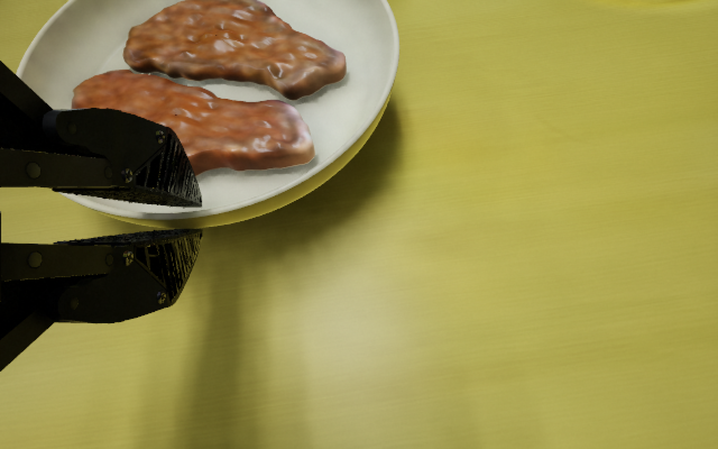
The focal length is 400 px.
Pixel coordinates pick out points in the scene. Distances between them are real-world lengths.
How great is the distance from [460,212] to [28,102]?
0.202 m

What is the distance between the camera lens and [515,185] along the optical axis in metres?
0.244

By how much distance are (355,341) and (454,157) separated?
5.20 inches

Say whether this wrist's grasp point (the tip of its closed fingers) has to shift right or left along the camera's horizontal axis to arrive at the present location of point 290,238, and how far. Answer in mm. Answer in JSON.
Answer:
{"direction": "right", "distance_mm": 41}

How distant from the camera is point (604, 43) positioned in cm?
29.4

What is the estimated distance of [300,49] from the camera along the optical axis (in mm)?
234

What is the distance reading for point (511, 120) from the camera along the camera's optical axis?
26.7 cm

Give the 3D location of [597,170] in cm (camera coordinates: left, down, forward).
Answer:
(-14.8, -3.4, 24.6)

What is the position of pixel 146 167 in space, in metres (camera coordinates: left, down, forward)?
(0.072, -0.019, 0.135)

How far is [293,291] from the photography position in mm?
222

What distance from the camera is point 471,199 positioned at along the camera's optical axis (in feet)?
0.793

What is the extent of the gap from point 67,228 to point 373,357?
206 millimetres

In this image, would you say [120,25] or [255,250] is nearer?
[255,250]

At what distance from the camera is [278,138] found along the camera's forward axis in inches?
8.07

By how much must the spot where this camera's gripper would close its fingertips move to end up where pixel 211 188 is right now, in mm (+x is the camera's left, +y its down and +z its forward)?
(-3, -16, 16)

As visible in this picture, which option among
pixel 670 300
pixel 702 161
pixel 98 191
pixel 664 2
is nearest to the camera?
pixel 98 191

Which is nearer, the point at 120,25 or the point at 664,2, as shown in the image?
the point at 120,25

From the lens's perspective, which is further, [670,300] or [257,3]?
[257,3]

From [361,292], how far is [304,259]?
3.9 centimetres

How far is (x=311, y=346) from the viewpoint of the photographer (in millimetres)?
208

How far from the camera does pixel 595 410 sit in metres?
0.188

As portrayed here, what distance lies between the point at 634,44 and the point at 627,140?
93mm

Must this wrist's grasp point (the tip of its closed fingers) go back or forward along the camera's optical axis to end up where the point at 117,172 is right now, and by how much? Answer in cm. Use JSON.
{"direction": "back", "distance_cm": 7.7}

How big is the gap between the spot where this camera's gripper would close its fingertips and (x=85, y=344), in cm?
9.7

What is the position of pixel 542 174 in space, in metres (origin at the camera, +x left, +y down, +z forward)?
(-0.114, -0.031, 0.247)

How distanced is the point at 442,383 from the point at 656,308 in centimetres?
12.0

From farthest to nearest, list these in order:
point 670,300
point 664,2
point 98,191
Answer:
point 664,2, point 670,300, point 98,191
